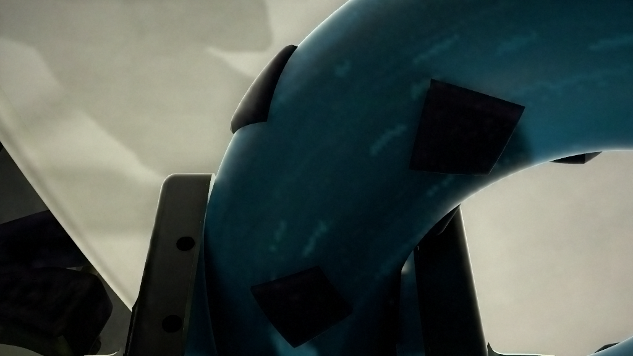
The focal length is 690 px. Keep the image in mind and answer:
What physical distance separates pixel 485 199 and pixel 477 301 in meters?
0.074

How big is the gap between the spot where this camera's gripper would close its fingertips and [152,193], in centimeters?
5.7

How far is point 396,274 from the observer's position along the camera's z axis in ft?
0.270

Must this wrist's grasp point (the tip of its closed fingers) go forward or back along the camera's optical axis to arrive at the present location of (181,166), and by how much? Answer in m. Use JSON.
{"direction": "forward", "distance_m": 0.042}

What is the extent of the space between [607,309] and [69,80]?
0.436 ft

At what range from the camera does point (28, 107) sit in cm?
13.5

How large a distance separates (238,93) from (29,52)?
3.9cm

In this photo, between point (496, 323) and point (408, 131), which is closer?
point (408, 131)

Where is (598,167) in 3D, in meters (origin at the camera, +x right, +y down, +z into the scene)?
(0.059, -0.002, 0.145)

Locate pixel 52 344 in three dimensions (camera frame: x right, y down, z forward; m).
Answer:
(-0.076, 0.048, 0.199)

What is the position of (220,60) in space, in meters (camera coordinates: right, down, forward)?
(-0.018, -0.022, 0.131)

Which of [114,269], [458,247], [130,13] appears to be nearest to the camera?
[458,247]

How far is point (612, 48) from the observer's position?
0.204 feet

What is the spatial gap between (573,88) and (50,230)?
0.219 m

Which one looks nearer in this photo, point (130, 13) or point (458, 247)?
point (458, 247)

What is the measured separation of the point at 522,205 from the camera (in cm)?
15.0

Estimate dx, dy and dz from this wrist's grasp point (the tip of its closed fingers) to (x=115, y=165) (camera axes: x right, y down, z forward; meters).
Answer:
(-0.041, -0.008, 0.042)

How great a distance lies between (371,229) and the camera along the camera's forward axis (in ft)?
0.236

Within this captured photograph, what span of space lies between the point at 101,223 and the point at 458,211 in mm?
91

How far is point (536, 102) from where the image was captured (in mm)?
64

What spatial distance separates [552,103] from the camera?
2.53 inches

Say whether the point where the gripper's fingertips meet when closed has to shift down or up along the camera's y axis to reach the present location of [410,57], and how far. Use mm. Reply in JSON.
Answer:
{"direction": "up", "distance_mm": 17}

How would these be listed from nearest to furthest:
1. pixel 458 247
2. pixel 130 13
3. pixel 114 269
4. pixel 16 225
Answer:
pixel 458 247 → pixel 130 13 → pixel 114 269 → pixel 16 225

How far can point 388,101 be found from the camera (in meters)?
0.066

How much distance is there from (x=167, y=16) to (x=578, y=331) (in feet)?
0.404

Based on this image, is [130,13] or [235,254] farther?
[130,13]

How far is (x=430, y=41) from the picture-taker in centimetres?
6.5
